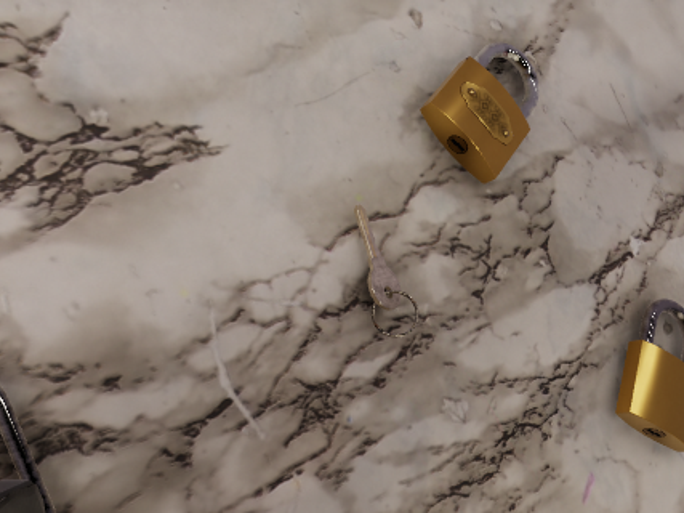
distance camera to the brass padlock at column 649, row 385:
11.9 inches.
camera range to the key at column 386, row 279:
10.2 inches.
true distance the key at column 386, row 279 to the brass padlock at column 649, row 385:
4.7 inches.
spatial distance the point at column 579, row 129 to the point at column 454, row 326:
4.5 inches.
farther from camera (the point at column 540, row 441 vs the point at column 579, row 129):
The point at column 579, row 129.
the point at column 345, row 494 distance from viewpoint:
9.4 inches.
the point at column 591, row 335 depth estimate:
12.2 inches.
